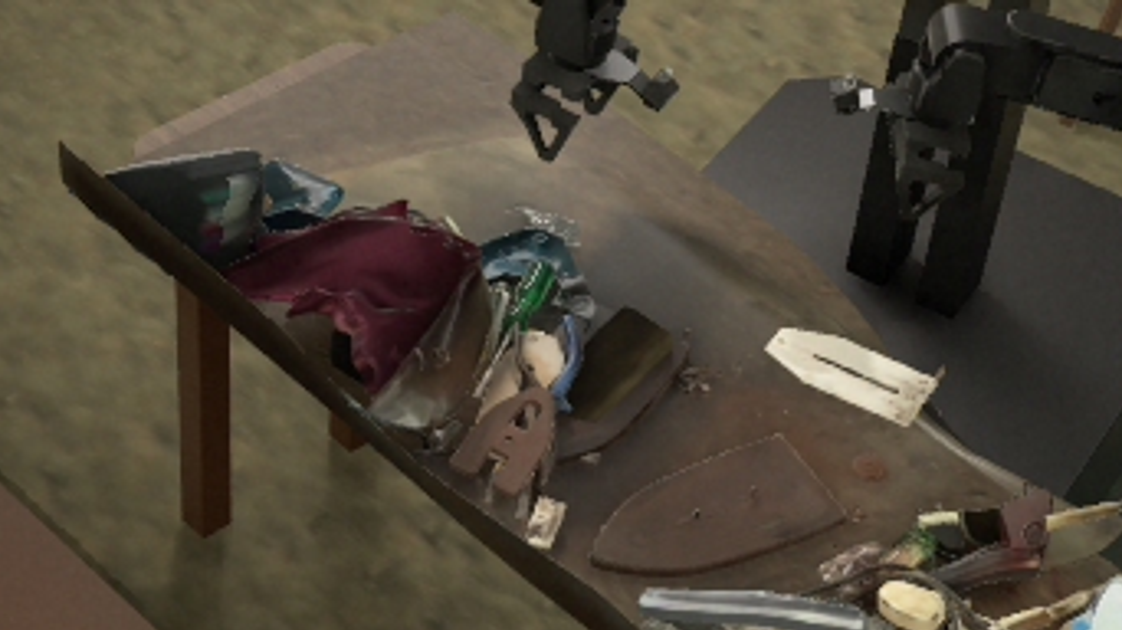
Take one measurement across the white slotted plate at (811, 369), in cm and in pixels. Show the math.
True size ≈ 17.0 cm
Edges: (764, 348), (927, 398)
Size in the image = √((927 − 764)² + (398 − 348)²) = 170 px
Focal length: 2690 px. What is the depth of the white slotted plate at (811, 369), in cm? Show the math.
Depth = focal length × true size / size in the image = 2690 × 17.0 / 170 = 269.0 cm
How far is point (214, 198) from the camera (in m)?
2.497
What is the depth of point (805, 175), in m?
3.329
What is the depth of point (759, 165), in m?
3.329
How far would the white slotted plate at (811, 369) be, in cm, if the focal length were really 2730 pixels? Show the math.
Depth = focal length × true size / size in the image = 2730 × 17.0 / 170 = 273.0 cm
